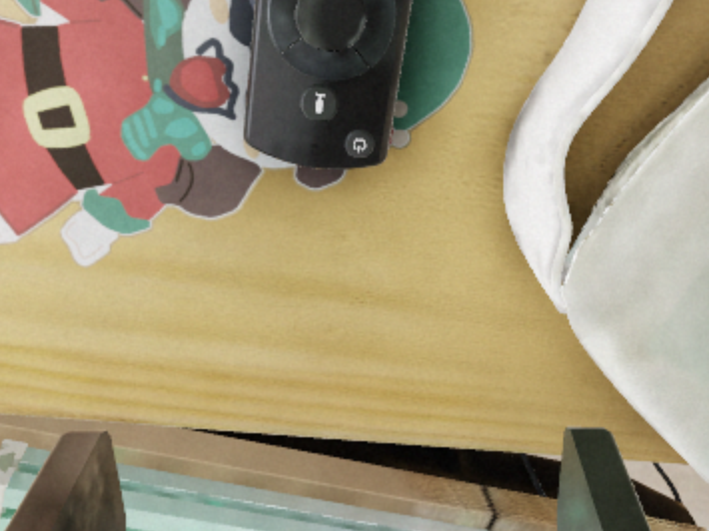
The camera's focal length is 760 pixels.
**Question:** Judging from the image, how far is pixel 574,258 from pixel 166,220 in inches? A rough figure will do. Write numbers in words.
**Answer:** Four inches

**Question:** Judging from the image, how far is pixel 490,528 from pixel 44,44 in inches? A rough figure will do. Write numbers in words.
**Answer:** Nineteen inches

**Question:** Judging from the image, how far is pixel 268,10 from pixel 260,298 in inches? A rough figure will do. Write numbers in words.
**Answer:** Three inches

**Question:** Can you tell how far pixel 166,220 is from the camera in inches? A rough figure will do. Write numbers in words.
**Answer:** Eight inches

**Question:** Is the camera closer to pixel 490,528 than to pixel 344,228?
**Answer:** No

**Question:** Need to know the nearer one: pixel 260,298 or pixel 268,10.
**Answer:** Pixel 268,10

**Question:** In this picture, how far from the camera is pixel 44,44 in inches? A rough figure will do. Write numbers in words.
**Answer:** Seven inches

